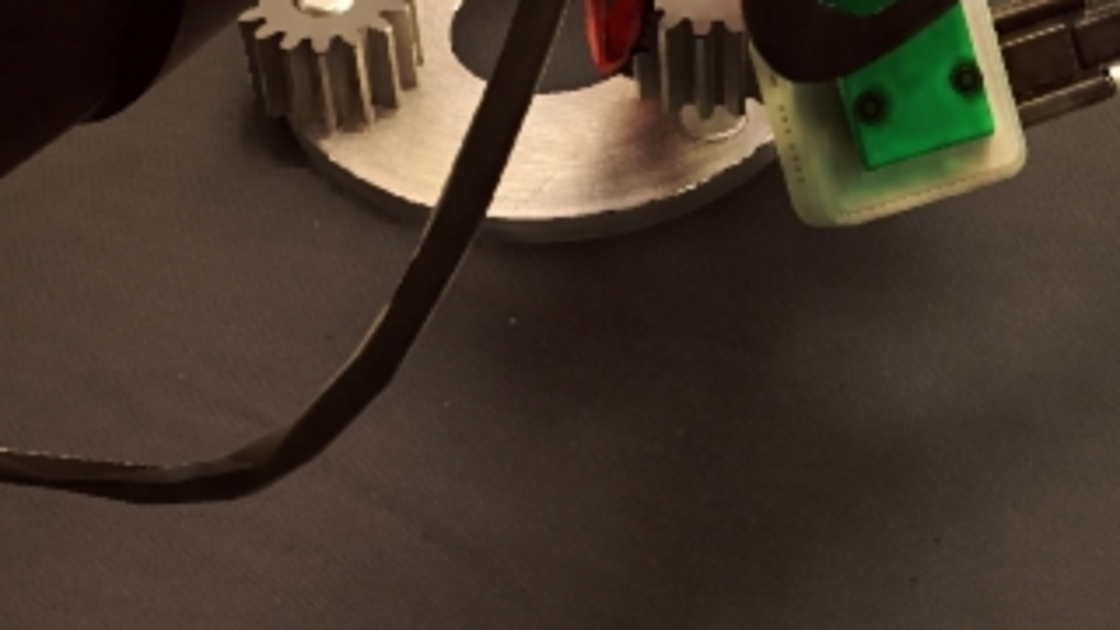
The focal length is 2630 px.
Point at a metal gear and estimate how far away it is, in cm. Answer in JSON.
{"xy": [285, 71], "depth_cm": 61.9}
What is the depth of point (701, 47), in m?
0.583
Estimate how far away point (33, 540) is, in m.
0.558
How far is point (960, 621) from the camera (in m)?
0.529
